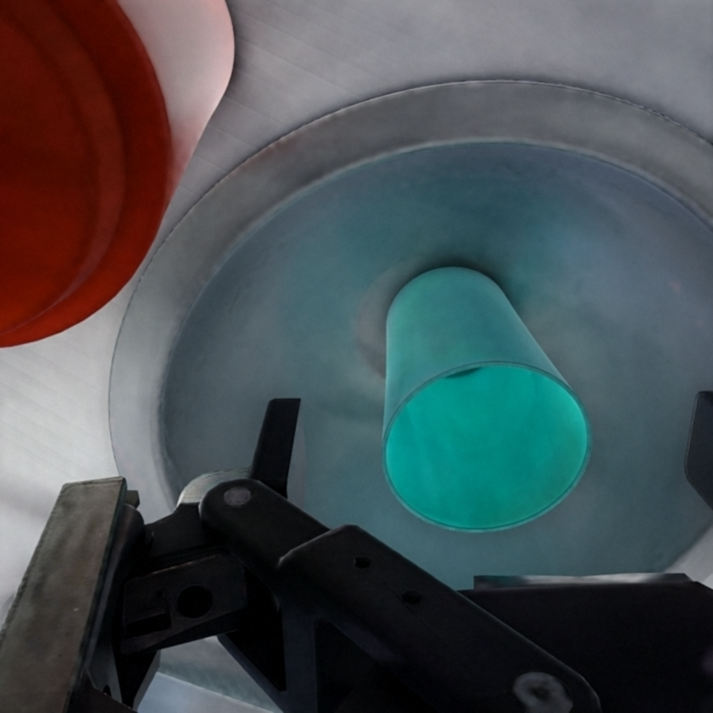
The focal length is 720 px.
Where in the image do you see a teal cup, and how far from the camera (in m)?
[461,360], 0.158 m

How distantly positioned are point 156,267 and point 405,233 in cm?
8.4

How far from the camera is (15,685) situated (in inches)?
2.92

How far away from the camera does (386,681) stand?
8.3 centimetres

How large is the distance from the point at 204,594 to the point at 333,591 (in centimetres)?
3.2

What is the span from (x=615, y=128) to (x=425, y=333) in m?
0.066

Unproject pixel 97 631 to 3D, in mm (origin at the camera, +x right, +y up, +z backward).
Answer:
(-31, -33, -86)

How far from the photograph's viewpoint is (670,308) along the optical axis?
19.0cm

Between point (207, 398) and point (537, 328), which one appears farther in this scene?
point (537, 328)

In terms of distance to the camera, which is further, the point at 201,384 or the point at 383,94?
the point at 201,384

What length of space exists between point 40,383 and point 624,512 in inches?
6.38

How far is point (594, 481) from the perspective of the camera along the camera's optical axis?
0.219 metres

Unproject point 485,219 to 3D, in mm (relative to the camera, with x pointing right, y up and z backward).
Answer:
(36, 39, -203)

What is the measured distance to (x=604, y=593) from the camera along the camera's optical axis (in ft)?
0.314

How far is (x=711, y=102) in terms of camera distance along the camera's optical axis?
0.137m

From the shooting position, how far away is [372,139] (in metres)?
0.135

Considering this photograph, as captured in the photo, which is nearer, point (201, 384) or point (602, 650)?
point (602, 650)

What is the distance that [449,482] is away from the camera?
0.191m
